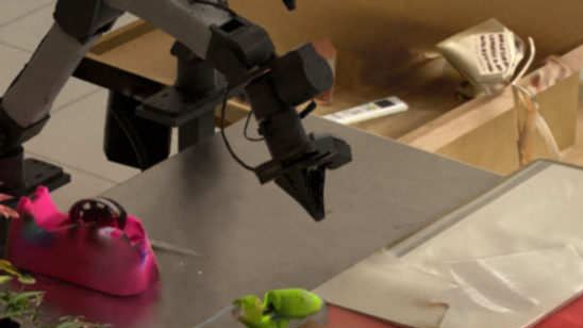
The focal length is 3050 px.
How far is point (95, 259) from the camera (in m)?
4.242
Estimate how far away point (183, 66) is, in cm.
480.0
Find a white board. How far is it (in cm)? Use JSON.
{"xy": [465, 262], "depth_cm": 434.1}
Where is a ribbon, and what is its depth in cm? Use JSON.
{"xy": [543, 127], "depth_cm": 568.5}
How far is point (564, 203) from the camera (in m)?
4.522
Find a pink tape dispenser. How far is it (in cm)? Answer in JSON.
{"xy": [61, 238], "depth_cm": 426.2}
